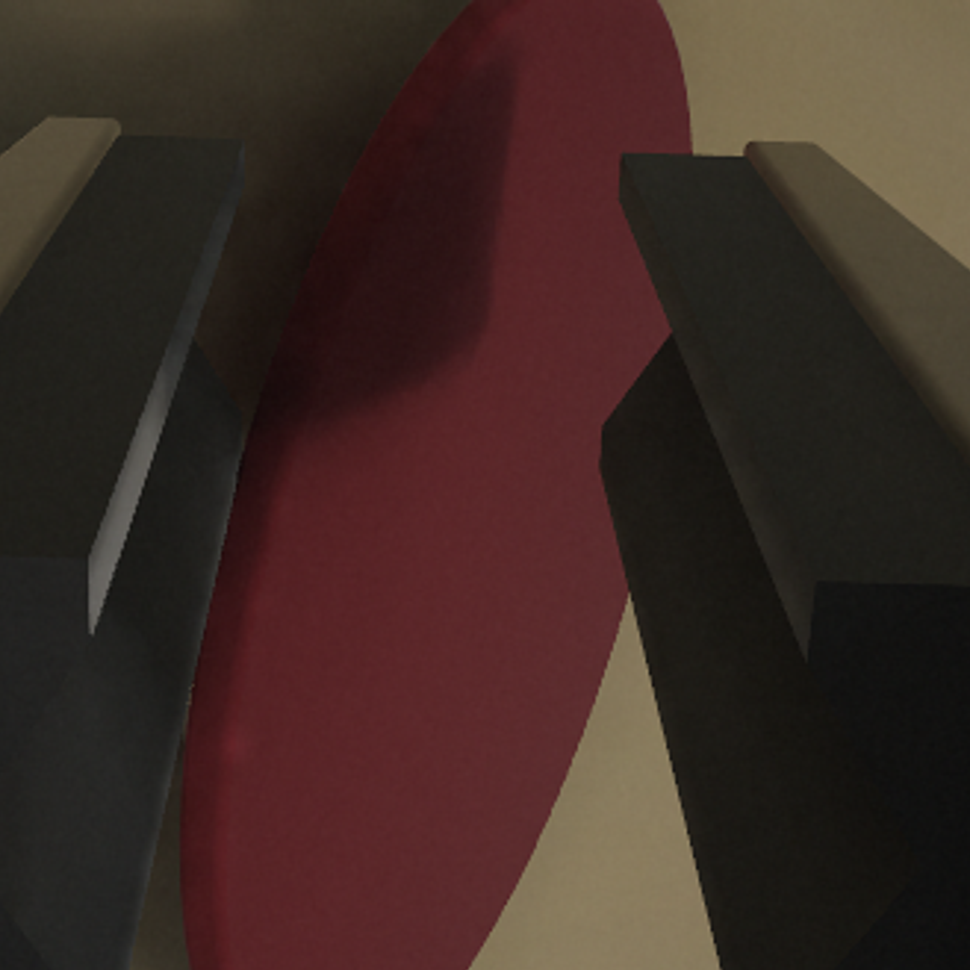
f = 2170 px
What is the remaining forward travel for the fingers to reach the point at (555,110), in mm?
about 30 millimeters

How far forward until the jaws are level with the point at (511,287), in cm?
about 2.7 centimeters

